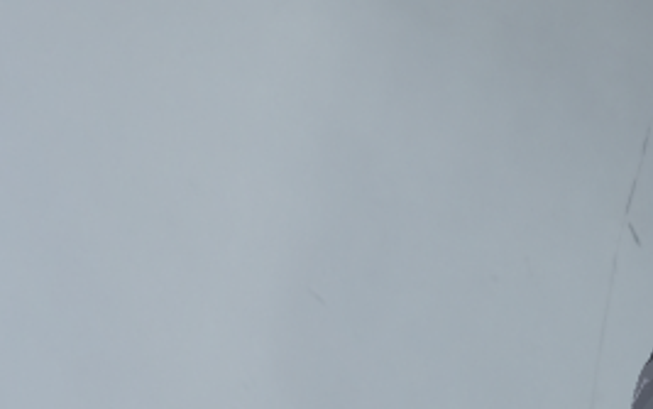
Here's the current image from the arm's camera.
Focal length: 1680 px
the spot at (x=319, y=295) range from camera (cm) ... 53
the spot at (x=419, y=37) range from camera (cm) ... 48
the spot at (x=233, y=135) range from camera (cm) ... 55
the spot at (x=113, y=211) range from camera (cm) ... 60
the spot at (x=490, y=246) range from camera (cm) ... 47
the spot at (x=59, y=405) range from camera (cm) ... 65
